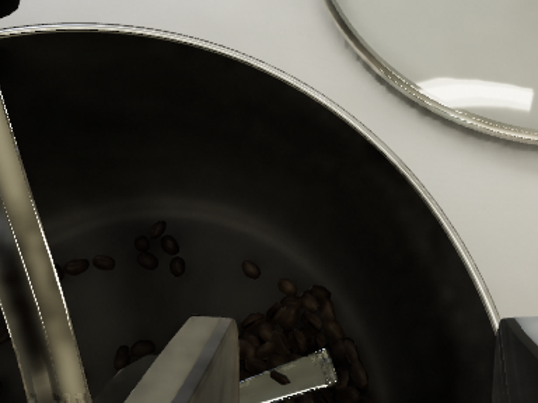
You're trying to reach the surface at 62,67. Move left or right? -> left
What's the approach-axis offset to the surface at 236,3 from the fingertips, in inches? -> approximately 9.0 inches
In the wrist camera's image, what's the vertical gap between the surface at 289,18 and the gripper's pointing direction, in inches? -> 3.3 inches up
How far does the arm still need to advance before the fingertips are even with the surface at 289,18, in inches? -> approximately 8.9 inches
How far do I shift left or right to line up with the surface at 289,18, in inches? -> 1.1 inches left
How should I move, left or right, to get my gripper in line with the surface at 236,3? -> left
How far must you still advance to be level with the surface at 62,67, in inches? -> approximately 4.4 inches
